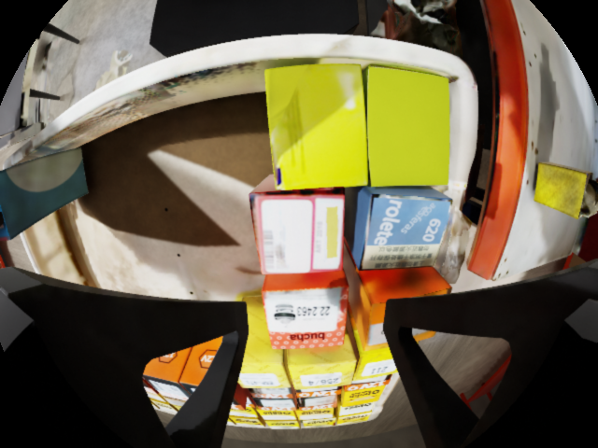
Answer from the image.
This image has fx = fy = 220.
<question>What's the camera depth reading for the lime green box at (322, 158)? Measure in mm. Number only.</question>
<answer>119</answer>
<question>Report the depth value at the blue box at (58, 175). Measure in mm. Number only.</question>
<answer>132</answer>
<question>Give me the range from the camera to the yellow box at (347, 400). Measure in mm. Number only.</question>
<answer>227</answer>
